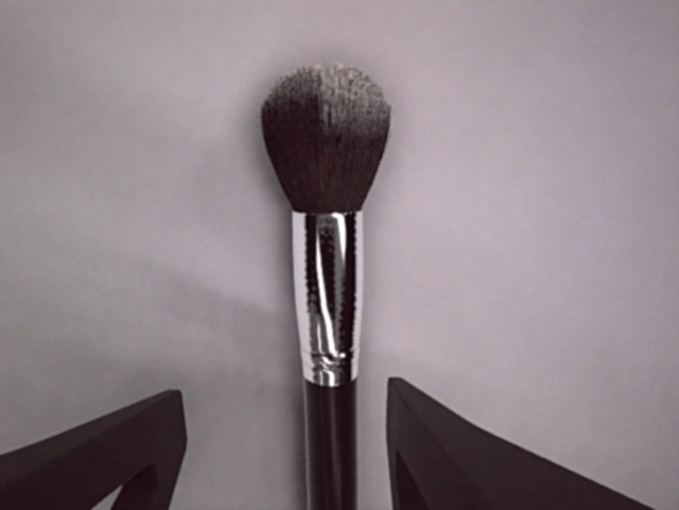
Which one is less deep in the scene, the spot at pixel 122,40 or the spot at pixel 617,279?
The spot at pixel 122,40
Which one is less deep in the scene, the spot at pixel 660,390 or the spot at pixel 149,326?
The spot at pixel 149,326
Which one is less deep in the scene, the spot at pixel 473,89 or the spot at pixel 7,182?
The spot at pixel 7,182
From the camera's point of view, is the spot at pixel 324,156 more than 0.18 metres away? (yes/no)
No
